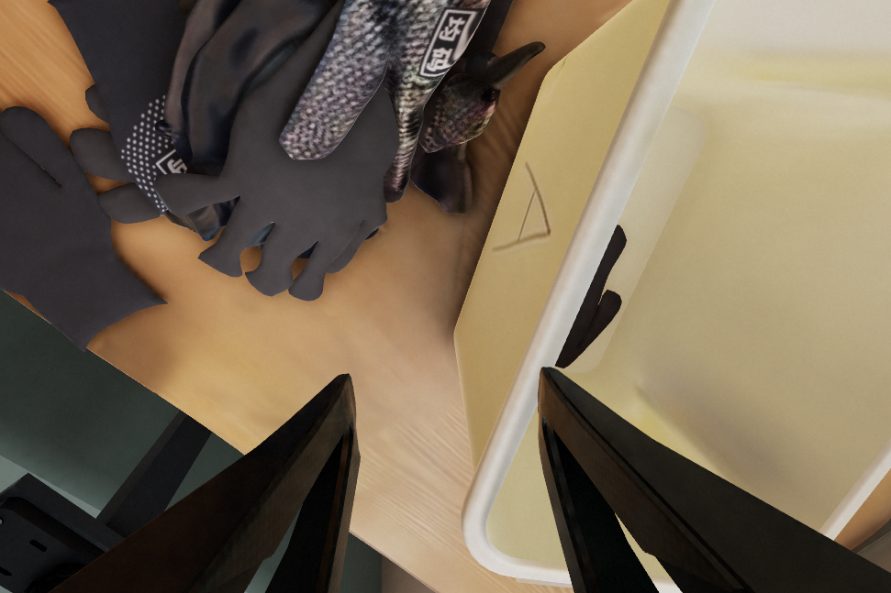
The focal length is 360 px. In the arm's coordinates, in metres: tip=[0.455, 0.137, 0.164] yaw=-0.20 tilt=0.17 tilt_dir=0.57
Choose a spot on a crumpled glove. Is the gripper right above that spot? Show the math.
Crumpled glove: at (444, 4)
Spot straight below the gripper: (405, 236)
Gap right in the picture ~ 0.024 m
Gap up in the picture ~ 0.128 m
Picture right, in the arm's axes = (cos(yaw), sin(yaw)) = (cos(-0.20), sin(-0.20)) = (0.980, -0.199)
Picture up, in the arm's axes = (-sin(yaw), cos(yaw)) = (0.199, 0.980)
Move = gap right * picture right + gap up * picture up = 0.024 * (0.980, -0.199) + 0.128 * (0.199, 0.980) = (0.049, 0.121) m
Target = tip + move = (0.455, 0.137) + (0.049, 0.121) = (0.504, 0.258) m
Length of the move = sqrt(0.049**2 + 0.121**2) = 0.131 m
Lined up (within 0.02 m)? 0.131 >= 0.02, so no
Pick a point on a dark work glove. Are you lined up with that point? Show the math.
Dark work glove: at (40, 225)
Spot straight below the gripper: (405, 236)
Gap right in the picture ~ -0.236 m
Gap up in the picture ~ 0.028 m
Picture right, in the arm's axes = (cos(yaw), sin(yaw)) = (cos(-0.20), sin(-0.20)) = (0.980, -0.199)
Picture up, in the arm's axes = (-sin(yaw), cos(yaw)) = (0.199, 0.980)
Move = gap right * picture right + gap up * picture up = -0.236 * (0.980, -0.199) + 0.028 * (0.199, 0.980) = (-0.226, 0.074) m
Target = tip + move = (0.455, 0.137) + (-0.226, 0.074) = (0.229, 0.211) m
Length of the move = sqrt((-0.226)**2 + 0.074**2) = 0.238 m
Lined up (within 0.02 m)? 0.238 >= 0.02, so no
